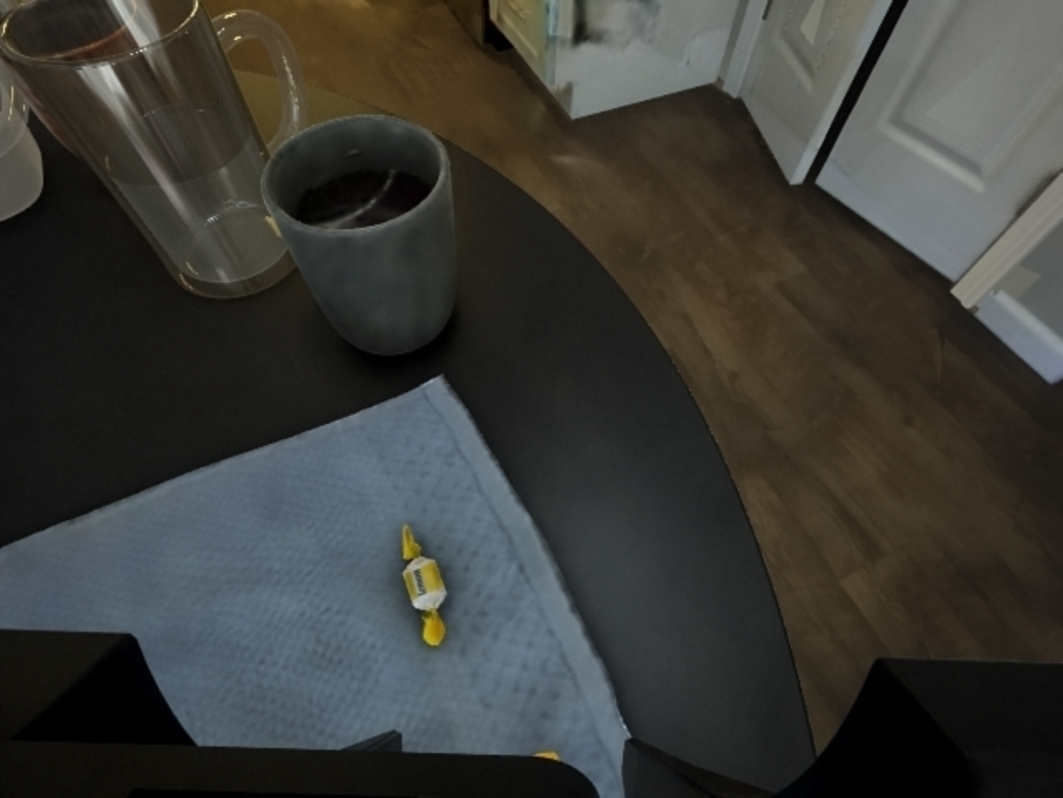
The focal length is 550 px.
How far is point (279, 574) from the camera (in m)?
0.26
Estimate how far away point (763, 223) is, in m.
1.51
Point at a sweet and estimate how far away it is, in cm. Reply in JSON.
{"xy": [426, 579], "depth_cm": 25.4}
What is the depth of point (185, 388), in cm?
32.7
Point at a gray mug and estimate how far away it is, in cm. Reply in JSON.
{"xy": [367, 276], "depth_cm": 26.5}
